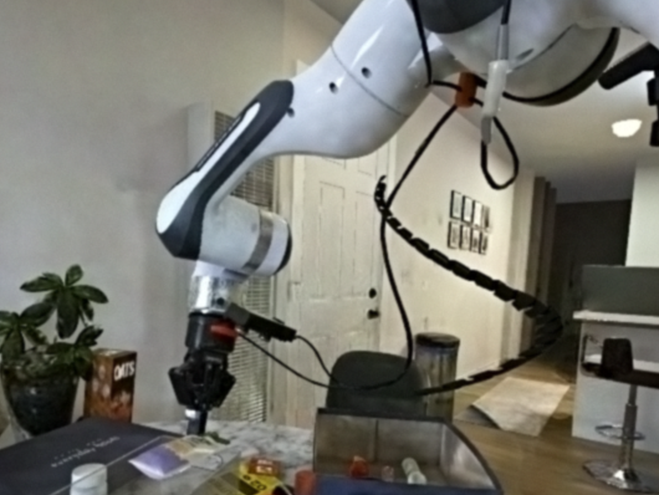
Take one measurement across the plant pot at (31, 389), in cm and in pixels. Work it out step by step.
Real span ~ 34.3 cm
Edge pixels: (29, 280), (73, 406)
Apparent span = sqrt((73 - 29)**2 + (406 - 280)**2) = 133 px
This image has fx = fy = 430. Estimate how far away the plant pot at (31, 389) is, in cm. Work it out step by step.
Depth = focal length * real span / apparent span = 430 * 34.3 / 133 = 110.9 cm
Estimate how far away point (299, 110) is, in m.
0.434
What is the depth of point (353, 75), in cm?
41.2
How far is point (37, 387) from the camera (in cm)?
104.7
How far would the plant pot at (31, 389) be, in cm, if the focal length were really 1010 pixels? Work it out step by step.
Depth = focal length * real span / apparent span = 1010 * 34.3 / 133 = 260.5 cm
